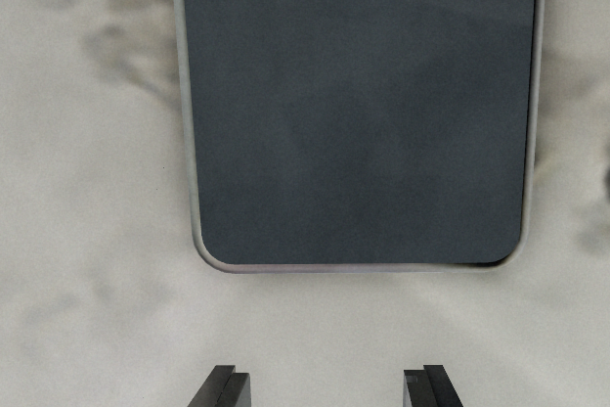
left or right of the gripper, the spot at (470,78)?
Right
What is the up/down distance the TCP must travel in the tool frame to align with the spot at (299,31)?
Up by 2.7 inches
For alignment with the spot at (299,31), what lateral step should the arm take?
Left by 0.3 inches
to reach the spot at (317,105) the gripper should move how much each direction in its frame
Left by 0.1 inches / up by 2.1 inches / forward by 0.9 inches
